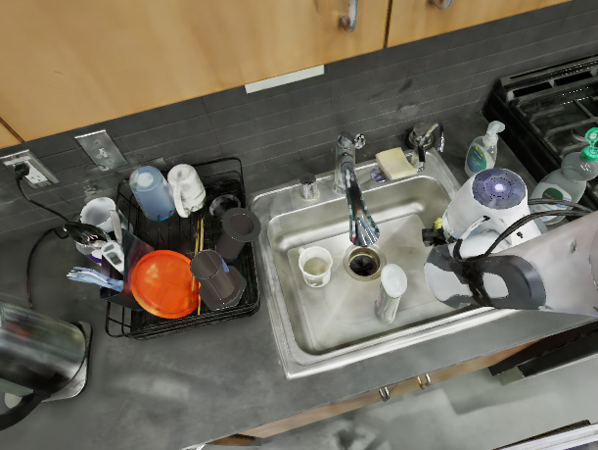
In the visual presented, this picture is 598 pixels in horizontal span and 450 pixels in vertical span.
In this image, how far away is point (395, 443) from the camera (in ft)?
4.617

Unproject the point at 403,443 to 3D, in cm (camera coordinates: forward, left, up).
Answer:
(140.5, -40.0, -83.4)

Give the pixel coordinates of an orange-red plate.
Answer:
[169, 278]

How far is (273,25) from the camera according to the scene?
405 mm

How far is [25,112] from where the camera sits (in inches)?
16.04

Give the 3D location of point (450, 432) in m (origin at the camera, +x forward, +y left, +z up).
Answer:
(1.411, -0.580, -0.795)

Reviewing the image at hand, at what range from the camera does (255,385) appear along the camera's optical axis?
74.7 centimetres

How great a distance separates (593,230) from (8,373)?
86.8cm

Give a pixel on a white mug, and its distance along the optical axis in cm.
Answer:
(191, 195), 88.0 cm

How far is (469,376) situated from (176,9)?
5.355ft

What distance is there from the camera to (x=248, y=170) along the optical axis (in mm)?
1017

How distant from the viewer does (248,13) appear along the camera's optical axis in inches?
15.23

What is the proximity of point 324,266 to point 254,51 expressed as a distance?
2.074ft

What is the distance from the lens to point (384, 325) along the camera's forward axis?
0.911 metres

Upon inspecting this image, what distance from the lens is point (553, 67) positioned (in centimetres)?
98.8

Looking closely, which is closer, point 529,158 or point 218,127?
point 218,127

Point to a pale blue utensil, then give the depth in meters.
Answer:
[89, 277], 0.718 meters

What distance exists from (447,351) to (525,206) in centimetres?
36.5

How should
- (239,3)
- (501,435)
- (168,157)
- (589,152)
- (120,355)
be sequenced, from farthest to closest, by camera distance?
(501,435)
(168,157)
(120,355)
(589,152)
(239,3)
